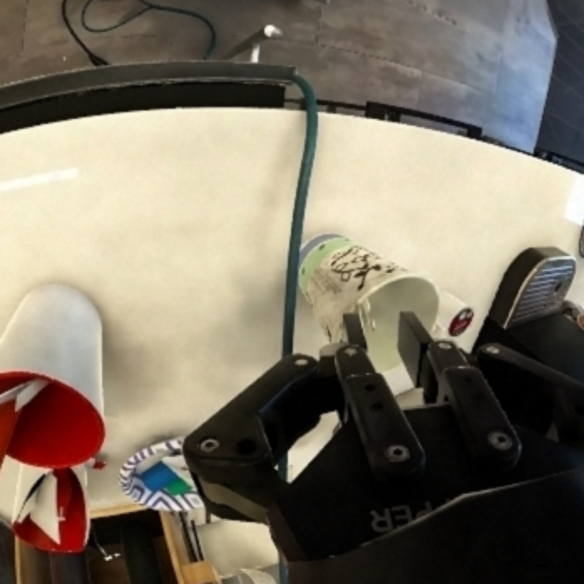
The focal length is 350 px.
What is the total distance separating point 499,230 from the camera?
39.8 centimetres

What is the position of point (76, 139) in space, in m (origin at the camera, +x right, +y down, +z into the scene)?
(-0.150, -0.104, 0.194)

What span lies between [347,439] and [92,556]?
58.5cm

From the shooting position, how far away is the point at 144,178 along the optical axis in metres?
0.228

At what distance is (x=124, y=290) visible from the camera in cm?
26.3

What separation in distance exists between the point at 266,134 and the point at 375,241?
15.2 centimetres

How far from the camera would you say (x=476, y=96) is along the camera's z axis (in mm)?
1231

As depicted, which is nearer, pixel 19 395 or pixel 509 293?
pixel 19 395

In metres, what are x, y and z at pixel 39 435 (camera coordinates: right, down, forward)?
(-0.187, 0.100, 0.194)

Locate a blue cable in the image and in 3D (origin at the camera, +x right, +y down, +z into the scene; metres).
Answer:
(312, 146), at (0.012, -0.102, 0.230)

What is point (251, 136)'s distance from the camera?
0.793ft

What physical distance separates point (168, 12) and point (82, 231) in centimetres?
94.7

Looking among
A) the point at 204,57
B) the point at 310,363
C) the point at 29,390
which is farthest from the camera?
the point at 204,57

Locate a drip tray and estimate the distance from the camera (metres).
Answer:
(522, 270), 0.423 metres

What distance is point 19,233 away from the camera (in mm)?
206

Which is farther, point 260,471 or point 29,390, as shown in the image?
point 29,390

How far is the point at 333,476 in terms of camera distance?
73 mm

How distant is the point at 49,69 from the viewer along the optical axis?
0.698 meters

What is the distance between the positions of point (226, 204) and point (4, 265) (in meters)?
0.188
